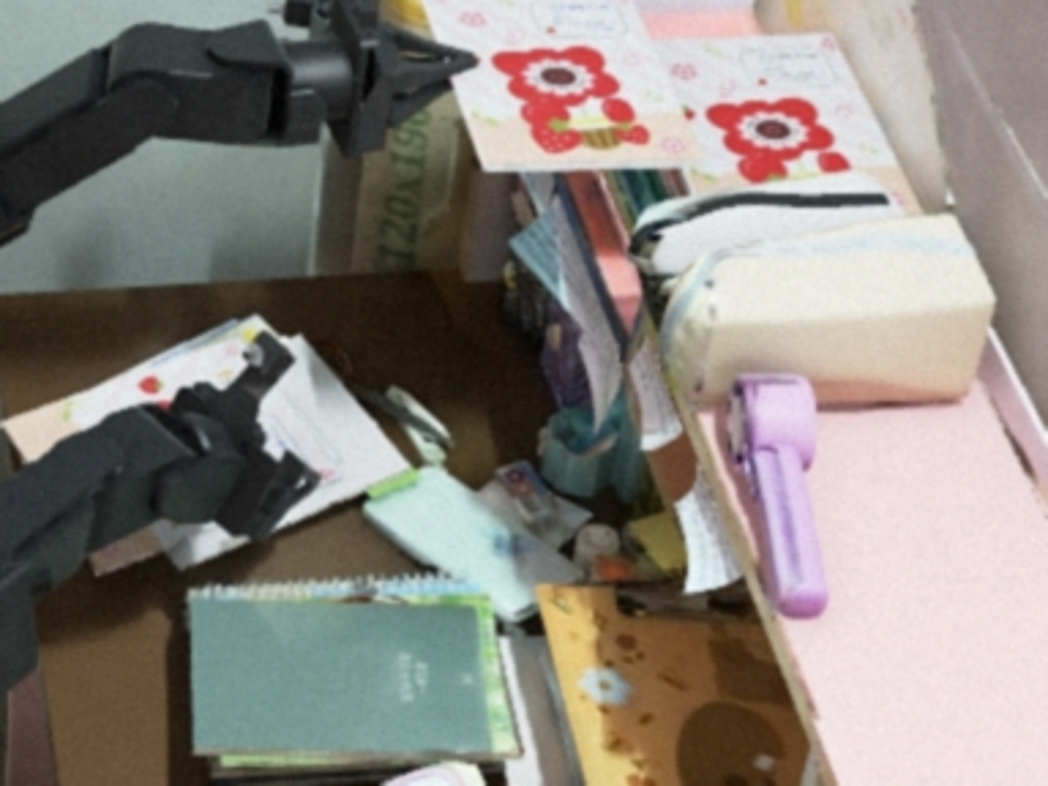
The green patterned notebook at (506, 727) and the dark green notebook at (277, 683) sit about 0.16 meters from each other.
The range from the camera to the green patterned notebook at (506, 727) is 2.18 meters.
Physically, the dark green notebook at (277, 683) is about 0.21 meters in length.
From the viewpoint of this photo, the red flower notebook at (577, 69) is 2.20 meters away.
